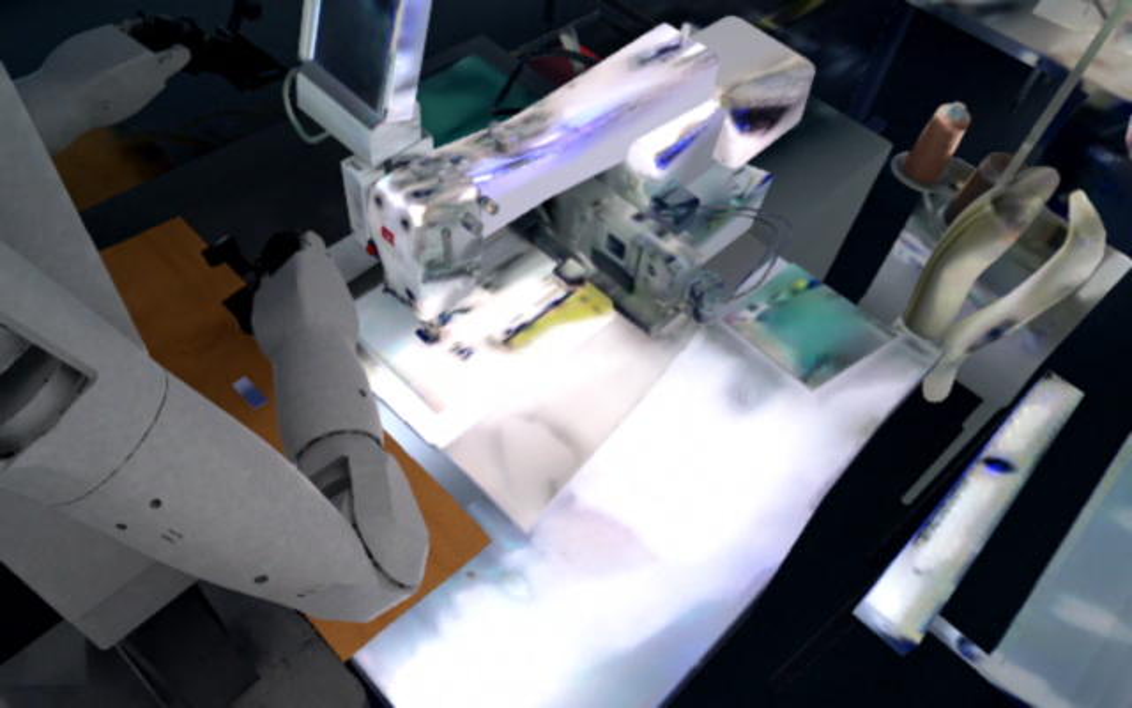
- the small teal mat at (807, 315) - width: 0.20 meters
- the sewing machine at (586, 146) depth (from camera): 1.18 meters
